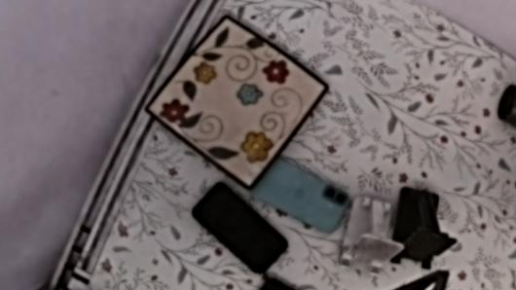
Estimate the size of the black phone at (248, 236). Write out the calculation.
True span ≈ 14.8 cm
Endpoints: (204, 195), (275, 261)
Apparent span = √((275 - 204)² + (261 - 195)²) = 97 px
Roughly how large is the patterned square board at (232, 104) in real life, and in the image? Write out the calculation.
True span ≈ 21.7 cm
Endpoints: (195, 152), (278, 46)
Apparent span = √((278 - 195)² + (152 - 46)²) = 135 px
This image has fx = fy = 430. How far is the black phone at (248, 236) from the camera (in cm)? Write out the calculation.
Depth = focal length · true span / apparent span = 430 · 14.8 / 97 = 65.6 cm
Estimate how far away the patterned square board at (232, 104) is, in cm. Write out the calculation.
Depth = focal length · true span / apparent span = 430 · 21.7 / 135 = 69.1 cm
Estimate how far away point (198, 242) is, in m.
0.66
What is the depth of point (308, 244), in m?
0.66
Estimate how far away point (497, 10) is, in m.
0.59
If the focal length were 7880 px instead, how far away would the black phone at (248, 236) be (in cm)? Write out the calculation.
Depth = focal length · true span / apparent span = 7880 · 14.8 / 97 = 1202.3 cm
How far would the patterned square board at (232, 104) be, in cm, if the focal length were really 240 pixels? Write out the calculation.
Depth = focal length · true span / apparent span = 240 · 21.7 / 135 = 38.6 cm
